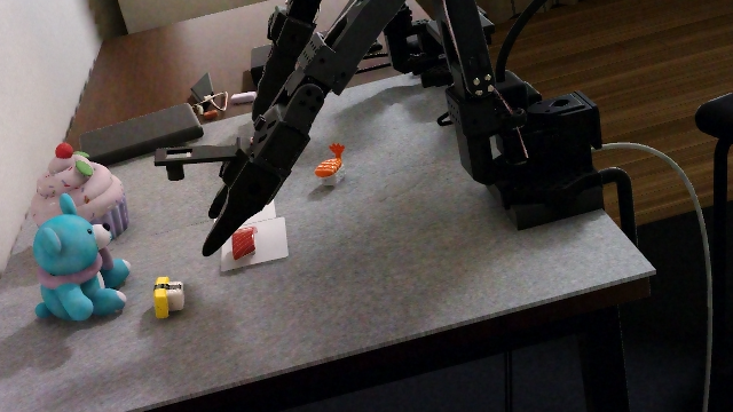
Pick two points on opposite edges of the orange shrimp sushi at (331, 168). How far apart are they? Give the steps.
Real span ~ 4.6 cm
Edge pixels: (323, 184), (344, 147)
Span in pixels = sqrt((344 - 323)**2 + (184 - 147)**2) = 43 px
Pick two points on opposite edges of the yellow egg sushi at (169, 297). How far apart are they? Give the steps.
Real span ~ 2.7 cm
Edge pixels: (153, 297), (184, 297)
Span in pixels = 184 - 153 = 31 px
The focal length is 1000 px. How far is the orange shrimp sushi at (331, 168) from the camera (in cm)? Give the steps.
Depth = focal length * real span / span in pixels = 1000 * 4.6 / 43 = 107.0 cm
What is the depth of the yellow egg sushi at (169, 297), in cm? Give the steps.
Depth = focal length * real span / span in pixels = 1000 * 2.7 / 31 = 87.1 cm
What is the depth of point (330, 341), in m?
0.769
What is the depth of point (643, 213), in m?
2.318
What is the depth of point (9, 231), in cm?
110.5
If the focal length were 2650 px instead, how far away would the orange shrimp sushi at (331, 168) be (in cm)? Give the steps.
Depth = focal length * real span / span in pixels = 2650 * 4.6 / 43 = 283.5 cm
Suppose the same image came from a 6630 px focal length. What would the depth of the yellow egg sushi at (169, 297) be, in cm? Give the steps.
Depth = focal length * real span / span in pixels = 6630 * 2.7 / 31 = 577.5 cm
